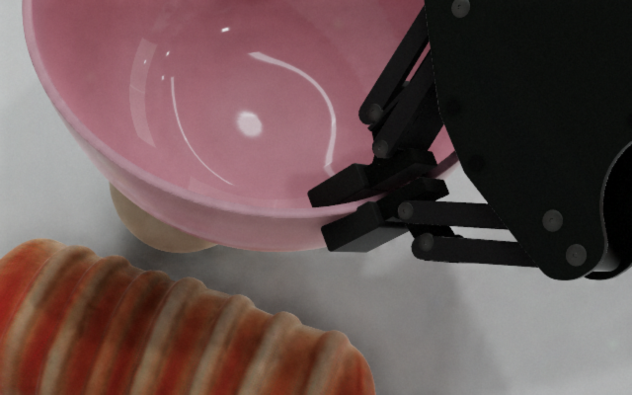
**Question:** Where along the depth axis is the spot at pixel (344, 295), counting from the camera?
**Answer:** 465 mm

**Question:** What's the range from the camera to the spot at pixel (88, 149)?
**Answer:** 353 mm

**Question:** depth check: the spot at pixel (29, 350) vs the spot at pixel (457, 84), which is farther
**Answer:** the spot at pixel (29, 350)

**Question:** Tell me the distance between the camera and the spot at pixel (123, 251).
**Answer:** 478 mm

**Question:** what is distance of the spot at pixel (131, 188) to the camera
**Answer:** 355 mm

